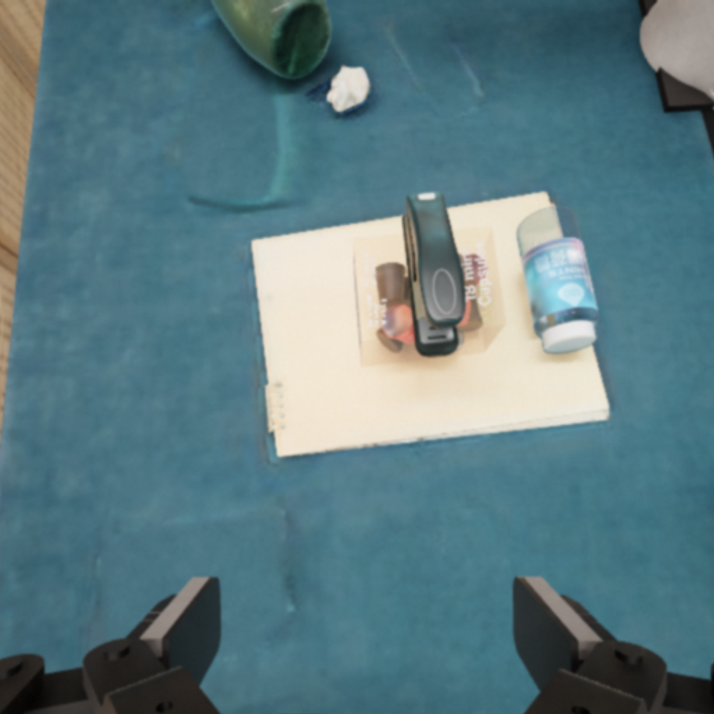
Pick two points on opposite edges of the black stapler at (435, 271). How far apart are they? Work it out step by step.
Real size ≈ 12.1 cm
Endpoints: (427, 192), (444, 356)
Size in the image = √((444 − 427)² + (356 − 192)²) = 165 px
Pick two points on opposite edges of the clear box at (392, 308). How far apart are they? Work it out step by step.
Real size ≈ 10.7 cm
Endpoints: (384, 236), (398, 362)
Size in the image = √((398 − 384)² + (362 − 236)²) = 127 px
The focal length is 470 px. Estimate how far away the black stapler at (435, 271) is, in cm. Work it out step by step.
Depth = focal length × real size / size in the image = 470 × 12.1 / 165 = 34.5 cm
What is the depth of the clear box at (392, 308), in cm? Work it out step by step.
Depth = focal length × real size / size in the image = 470 × 10.7 / 127 = 39.6 cm
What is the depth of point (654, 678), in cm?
8.4
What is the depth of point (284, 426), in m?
0.42
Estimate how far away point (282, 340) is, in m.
0.44
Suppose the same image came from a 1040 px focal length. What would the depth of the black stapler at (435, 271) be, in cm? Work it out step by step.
Depth = focal length × real size / size in the image = 1040 × 12.1 / 165 = 76.3 cm
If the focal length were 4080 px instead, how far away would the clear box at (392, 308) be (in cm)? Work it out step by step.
Depth = focal length × real size / size in the image = 4080 × 10.7 / 127 = 343.7 cm
